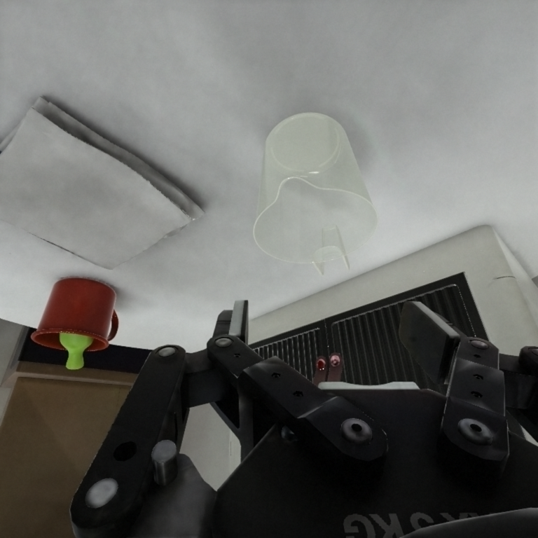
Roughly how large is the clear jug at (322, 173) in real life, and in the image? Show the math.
Actual size ≈ 10.5 cm
Endpoints: (311, 263), (330, 117)
Apparent size = √((330 - 311)² + (263 - 117)²) = 147 px
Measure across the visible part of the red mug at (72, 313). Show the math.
Actual size ≈ 10.6 cm
Endpoints: (45, 306), (118, 325)
Apparent size = √((118 - 45)² + (325 - 306)²) = 75 px
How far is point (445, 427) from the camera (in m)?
0.07
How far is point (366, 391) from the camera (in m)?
0.09
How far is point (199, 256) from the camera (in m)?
0.40
